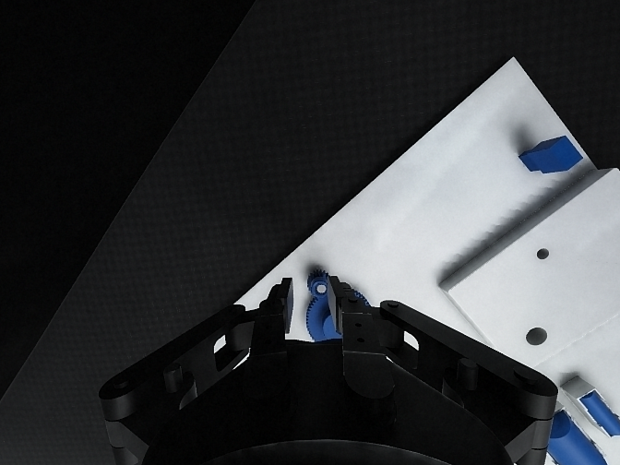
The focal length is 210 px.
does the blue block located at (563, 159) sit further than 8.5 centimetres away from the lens yes
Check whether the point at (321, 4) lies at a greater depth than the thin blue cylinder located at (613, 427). no
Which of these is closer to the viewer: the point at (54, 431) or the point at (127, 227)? the point at (127, 227)
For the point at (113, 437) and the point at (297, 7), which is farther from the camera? the point at (297, 7)
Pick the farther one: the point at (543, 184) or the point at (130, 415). the point at (543, 184)
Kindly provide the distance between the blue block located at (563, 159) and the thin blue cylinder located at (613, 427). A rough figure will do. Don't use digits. twenty-five centimetres
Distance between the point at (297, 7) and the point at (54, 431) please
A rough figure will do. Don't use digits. fifty-two centimetres
